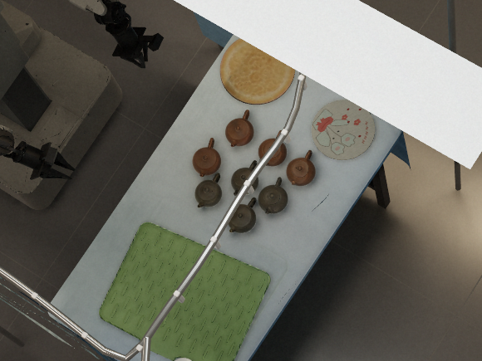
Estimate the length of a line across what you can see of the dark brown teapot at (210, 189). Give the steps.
Real span ≈ 7.5 cm
Edge pixels: (194, 191), (221, 189)
Span in the image = √((221 − 194)² + (191 − 189)²) = 27 px
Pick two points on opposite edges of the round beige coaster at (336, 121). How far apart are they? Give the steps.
Real span ≈ 17.6 cm
Edge pixels: (315, 116), (370, 144)
Span in the image = √((370 − 315)² + (144 − 116)²) = 62 px
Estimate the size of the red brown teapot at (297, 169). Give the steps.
Real span ≈ 8.1 cm
Edge pixels: (285, 172), (314, 166)
Span in the image = √((314 − 285)² + (172 − 166)²) = 30 px
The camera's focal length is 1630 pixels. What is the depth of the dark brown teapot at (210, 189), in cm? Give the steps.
Distance from the camera = focal length × real span / span in the image = 1630 × 7.5 / 27 = 452.8 cm
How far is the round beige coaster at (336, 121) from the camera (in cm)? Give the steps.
Distance from the camera = focal length × real span / span in the image = 1630 × 17.6 / 62 = 462.7 cm
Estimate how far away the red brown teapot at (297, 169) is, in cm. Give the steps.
Distance from the camera = focal length × real span / span in the image = 1630 × 8.1 / 30 = 440.1 cm
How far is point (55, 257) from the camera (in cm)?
531.3
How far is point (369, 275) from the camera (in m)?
5.153
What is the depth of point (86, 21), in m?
5.546
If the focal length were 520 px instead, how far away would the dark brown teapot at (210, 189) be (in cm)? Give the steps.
Distance from the camera = focal length × real span / span in the image = 520 × 7.5 / 27 = 144.4 cm
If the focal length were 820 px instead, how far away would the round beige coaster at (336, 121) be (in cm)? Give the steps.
Distance from the camera = focal length × real span / span in the image = 820 × 17.6 / 62 = 232.8 cm
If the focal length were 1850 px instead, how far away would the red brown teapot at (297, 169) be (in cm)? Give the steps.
Distance from the camera = focal length × real span / span in the image = 1850 × 8.1 / 30 = 499.5 cm
